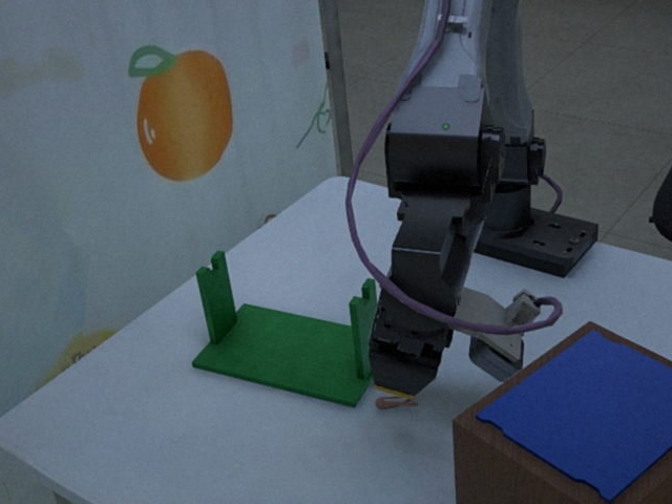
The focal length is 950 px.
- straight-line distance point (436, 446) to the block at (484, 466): 21 cm
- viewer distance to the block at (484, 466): 65 cm
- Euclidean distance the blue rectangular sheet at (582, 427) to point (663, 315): 40 cm
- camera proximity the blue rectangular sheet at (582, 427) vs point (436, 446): The blue rectangular sheet at (582, 427)
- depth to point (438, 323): 70 cm
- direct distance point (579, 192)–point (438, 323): 207 cm
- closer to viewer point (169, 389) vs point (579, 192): Point (169, 389)
